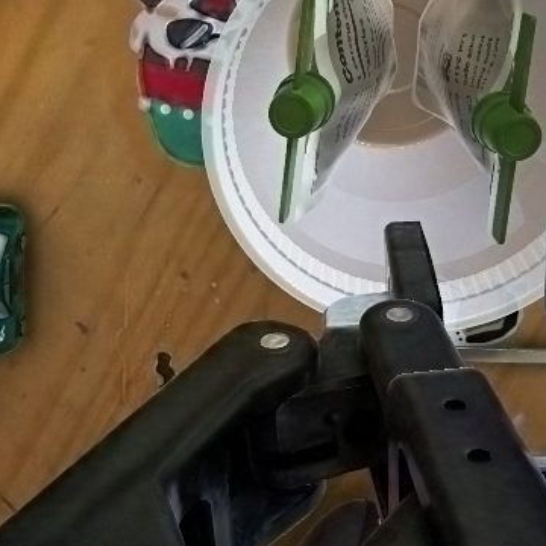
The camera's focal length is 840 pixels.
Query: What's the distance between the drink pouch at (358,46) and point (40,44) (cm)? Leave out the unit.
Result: 15
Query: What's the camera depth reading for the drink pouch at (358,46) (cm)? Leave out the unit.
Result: 26
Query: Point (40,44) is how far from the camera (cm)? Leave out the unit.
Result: 35
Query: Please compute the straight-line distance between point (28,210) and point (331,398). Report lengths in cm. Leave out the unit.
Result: 29
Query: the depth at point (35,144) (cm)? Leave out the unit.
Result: 37
